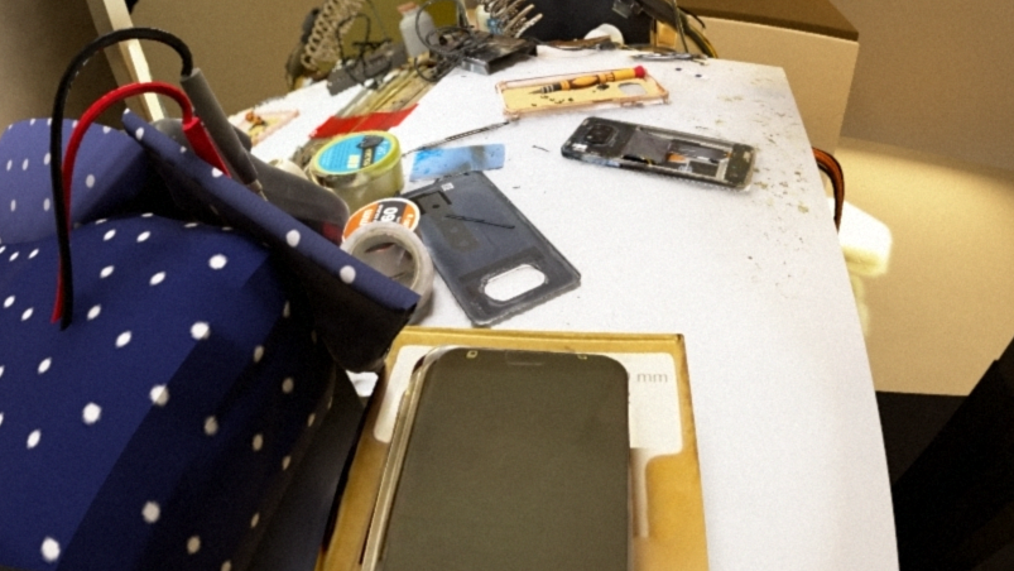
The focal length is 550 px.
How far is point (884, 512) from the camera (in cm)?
22.0
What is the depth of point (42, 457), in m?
0.081
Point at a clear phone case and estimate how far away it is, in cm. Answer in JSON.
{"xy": [513, 109], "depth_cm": 52.1}
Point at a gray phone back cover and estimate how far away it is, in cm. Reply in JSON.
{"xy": [461, 270], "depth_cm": 35.3}
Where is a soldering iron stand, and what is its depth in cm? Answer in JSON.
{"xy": [476, 61], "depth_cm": 62.0}
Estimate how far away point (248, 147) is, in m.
0.241
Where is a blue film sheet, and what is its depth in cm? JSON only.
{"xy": [448, 161], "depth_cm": 46.4}
